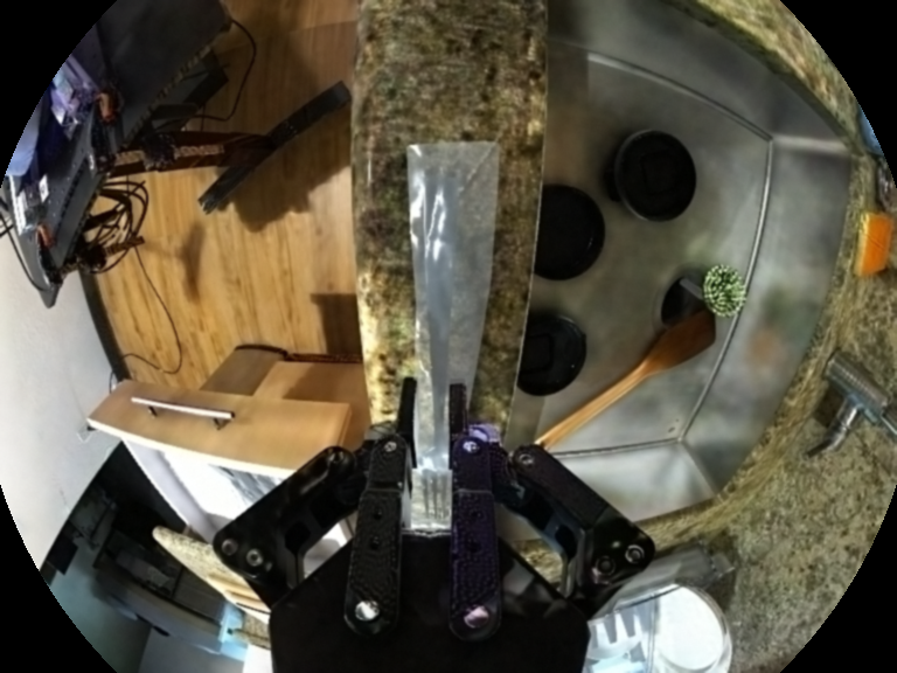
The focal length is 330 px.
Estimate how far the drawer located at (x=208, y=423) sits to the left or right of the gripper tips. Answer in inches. 12.1 inches to the left, roughly.
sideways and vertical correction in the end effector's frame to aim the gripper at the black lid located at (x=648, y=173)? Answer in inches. Move 8.4 inches to the right and 4.4 inches up.
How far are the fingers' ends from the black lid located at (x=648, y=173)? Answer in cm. Looks like 30.8 centimeters.
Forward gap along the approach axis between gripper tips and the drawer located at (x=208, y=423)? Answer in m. Something like 0.116 meters.
